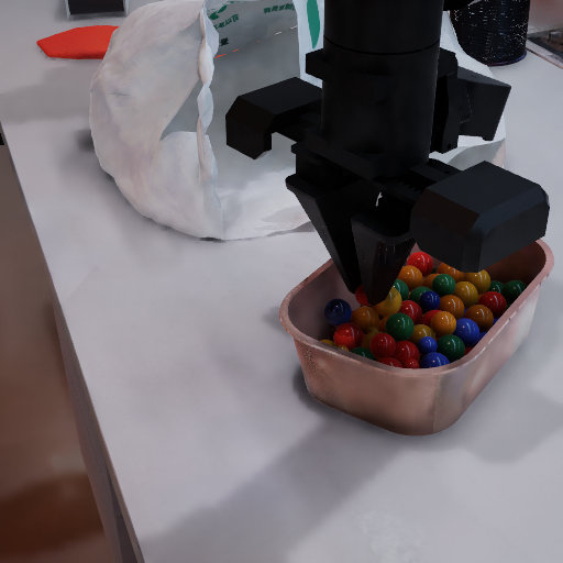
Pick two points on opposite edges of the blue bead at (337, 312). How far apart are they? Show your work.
Real size ≈ 1.6 cm
Edge pixels: (324, 312), (351, 312)
Apparent size = 351 - 324 = 27 px
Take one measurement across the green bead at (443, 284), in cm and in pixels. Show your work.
Real size ≈ 1.4 cm
Edge pixels: (432, 288), (455, 281)
Apparent size = sqrt((455 - 432)^2 + (288 - 281)^2) = 24 px
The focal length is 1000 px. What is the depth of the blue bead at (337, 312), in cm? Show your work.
Depth = focal length * real size / apparent size = 1000 * 1.6 / 27 = 59.3 cm
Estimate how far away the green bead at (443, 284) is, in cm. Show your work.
Depth = focal length * real size / apparent size = 1000 * 1.4 / 24 = 58.3 cm
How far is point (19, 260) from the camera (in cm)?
223.5
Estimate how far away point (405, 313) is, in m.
0.592
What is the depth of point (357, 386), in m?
0.538
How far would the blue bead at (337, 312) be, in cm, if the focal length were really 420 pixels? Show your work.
Depth = focal length * real size / apparent size = 420 * 1.6 / 27 = 24.9 cm
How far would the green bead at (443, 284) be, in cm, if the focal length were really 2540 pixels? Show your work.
Depth = focal length * real size / apparent size = 2540 * 1.4 / 24 = 148.2 cm
